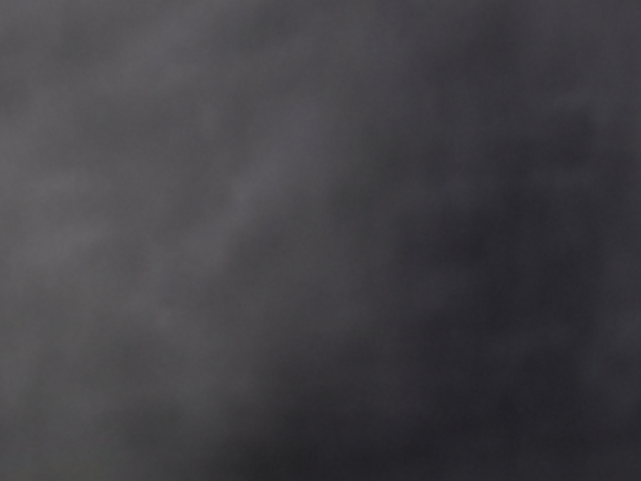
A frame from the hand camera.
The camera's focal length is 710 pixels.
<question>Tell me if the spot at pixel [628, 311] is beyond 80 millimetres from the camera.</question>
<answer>yes</answer>
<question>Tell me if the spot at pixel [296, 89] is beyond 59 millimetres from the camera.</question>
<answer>yes</answer>
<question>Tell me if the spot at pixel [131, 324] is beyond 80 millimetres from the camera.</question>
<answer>yes</answer>
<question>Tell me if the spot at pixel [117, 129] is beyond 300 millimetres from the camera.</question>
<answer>no</answer>
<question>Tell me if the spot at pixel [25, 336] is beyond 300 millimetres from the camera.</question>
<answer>no</answer>
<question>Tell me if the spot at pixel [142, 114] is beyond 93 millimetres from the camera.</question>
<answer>yes</answer>
